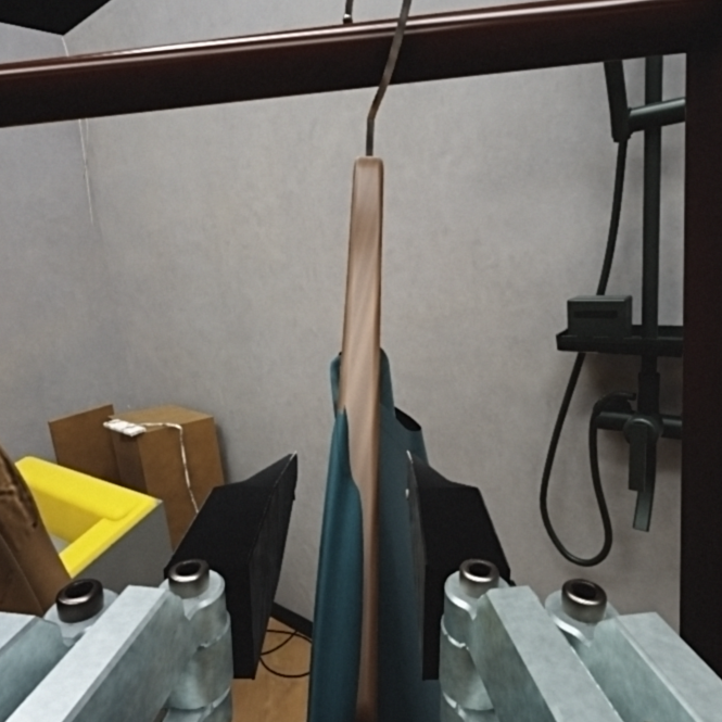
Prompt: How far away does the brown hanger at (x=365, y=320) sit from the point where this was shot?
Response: Approximately 17.2 cm

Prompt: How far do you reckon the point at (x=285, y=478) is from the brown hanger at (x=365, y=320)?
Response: Approximately 7.0 cm

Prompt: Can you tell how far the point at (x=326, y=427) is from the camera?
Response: Approximately 157.9 cm

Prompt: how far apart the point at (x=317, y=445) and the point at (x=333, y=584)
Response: Approximately 153.1 cm

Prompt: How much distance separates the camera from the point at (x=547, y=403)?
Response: Approximately 112.4 cm

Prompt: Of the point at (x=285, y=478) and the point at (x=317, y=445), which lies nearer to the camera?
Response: The point at (x=285, y=478)

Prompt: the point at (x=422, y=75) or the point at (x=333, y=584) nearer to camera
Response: The point at (x=333, y=584)

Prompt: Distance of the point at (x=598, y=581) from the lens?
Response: Approximately 114.6 cm

